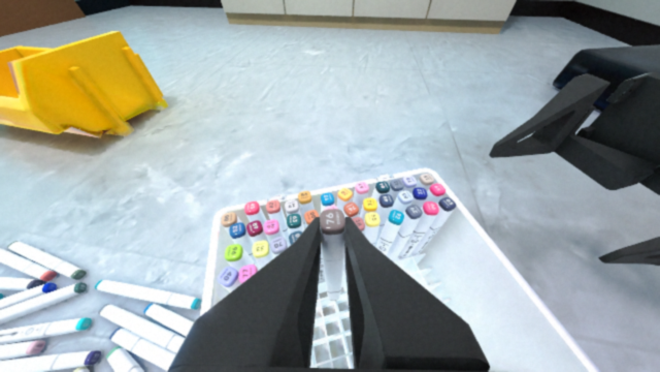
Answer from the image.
Would you say the white marker at (330,220) or the yellow plastic crate at (98,65) is farther from the camera? Tell me briefly.
The yellow plastic crate is further.

Would you say the point at (332,241) or the point at (218,128) is farther from the camera? Tell me briefly.
The point at (218,128) is further.

Would you say the point at (573,32) or the point at (268,86) is farther from the camera? Tell me briefly.
The point at (573,32) is further.

Would you say the point at (489,260) or the point at (257,92) is farther from the camera? Tell me briefly.
The point at (257,92) is further.

depth of the point at (93,181)
Round it. Tell me briefly.
43 cm from the camera.

